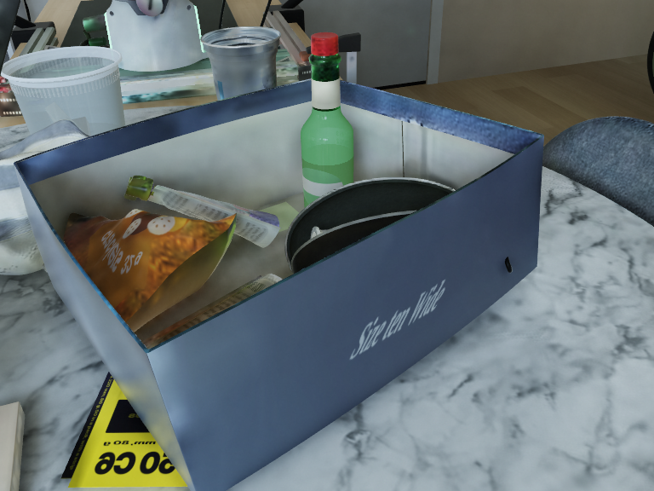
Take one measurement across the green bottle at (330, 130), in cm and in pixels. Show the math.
Real size ≈ 4.6 cm
Endpoints: (301, 130), (353, 130)
Apparent size = 353 − 301 = 52 px
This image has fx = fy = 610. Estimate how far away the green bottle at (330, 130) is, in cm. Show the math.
Distance = focal length × real size / apparent size = 610 × 4.6 / 52 = 54.0 cm
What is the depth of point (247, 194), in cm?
61.6
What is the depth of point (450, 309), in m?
0.430
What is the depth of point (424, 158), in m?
0.540
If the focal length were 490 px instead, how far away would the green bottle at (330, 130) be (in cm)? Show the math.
Distance = focal length × real size / apparent size = 490 × 4.6 / 52 = 43.3 cm
